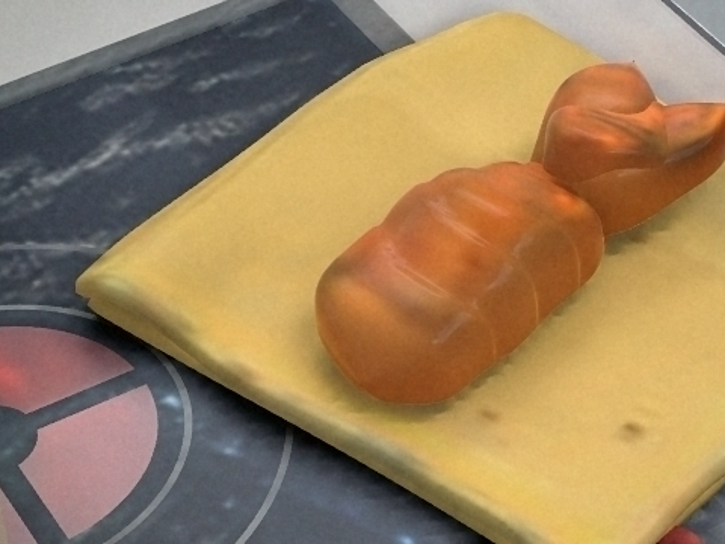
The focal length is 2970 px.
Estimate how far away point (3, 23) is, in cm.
52.6
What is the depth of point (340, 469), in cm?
42.8
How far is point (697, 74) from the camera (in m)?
0.501
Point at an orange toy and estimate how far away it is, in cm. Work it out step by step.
Pixel: (632, 154)
Edges: (481, 166), (585, 283)
Size in pixels = √((585 − 481)² + (283 − 166)²) = 157 px
Physical size ≈ 2.4 cm
Depth = focal length × physical size / size in pixels = 2970 × 2.4 / 157 = 45.4 cm
